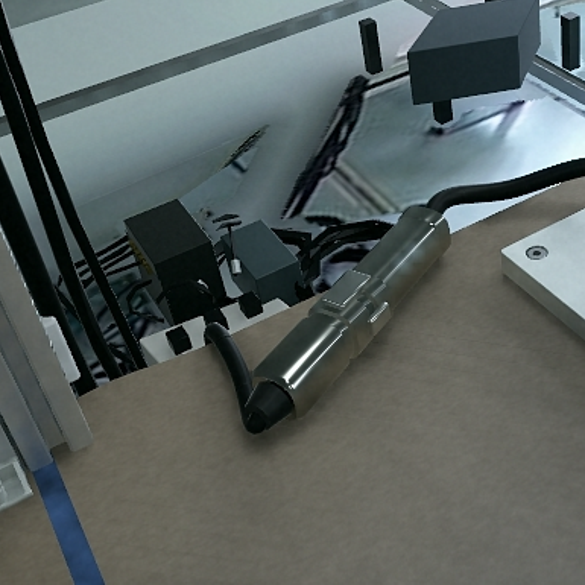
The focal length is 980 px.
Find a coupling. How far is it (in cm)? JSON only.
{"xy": [283, 392], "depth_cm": 43.5}
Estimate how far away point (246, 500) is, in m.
0.416
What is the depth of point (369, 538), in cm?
39.5
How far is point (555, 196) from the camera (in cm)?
57.3
